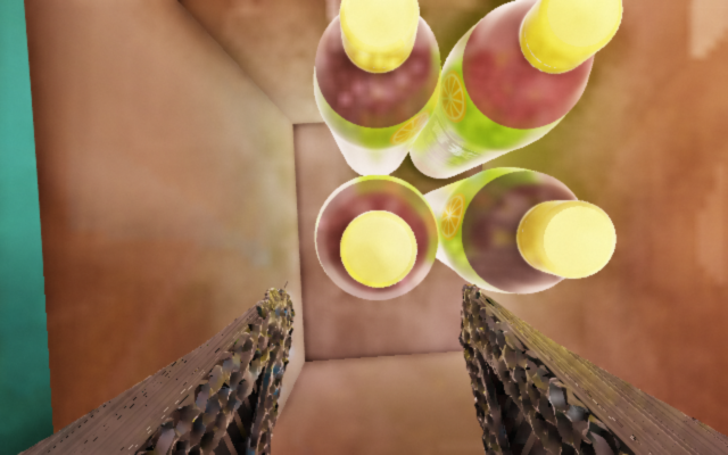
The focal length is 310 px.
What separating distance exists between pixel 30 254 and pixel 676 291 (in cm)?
21.5

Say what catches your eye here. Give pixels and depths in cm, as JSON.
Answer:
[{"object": "bottle", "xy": [381, 138], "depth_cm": 16.9}]

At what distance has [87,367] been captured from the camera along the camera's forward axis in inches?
3.75

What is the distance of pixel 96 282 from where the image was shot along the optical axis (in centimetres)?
9.9

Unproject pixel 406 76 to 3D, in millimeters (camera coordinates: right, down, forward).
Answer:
(19, -68, 138)

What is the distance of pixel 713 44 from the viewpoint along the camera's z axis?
114 millimetres

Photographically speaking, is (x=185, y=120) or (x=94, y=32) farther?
(x=185, y=120)

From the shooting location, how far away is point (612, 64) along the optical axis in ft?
0.53

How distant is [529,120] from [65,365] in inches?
7.96

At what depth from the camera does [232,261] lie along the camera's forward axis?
19.5 centimetres

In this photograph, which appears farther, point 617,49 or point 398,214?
point 617,49

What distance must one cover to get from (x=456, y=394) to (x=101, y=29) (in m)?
0.34

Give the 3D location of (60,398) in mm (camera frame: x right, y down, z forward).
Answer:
(-86, 49, 87)

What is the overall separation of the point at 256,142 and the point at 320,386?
0.25 metres

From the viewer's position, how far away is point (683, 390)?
0.13 m

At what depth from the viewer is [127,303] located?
0.367ft

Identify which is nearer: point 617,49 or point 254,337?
point 254,337

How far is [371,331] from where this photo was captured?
37.4 centimetres
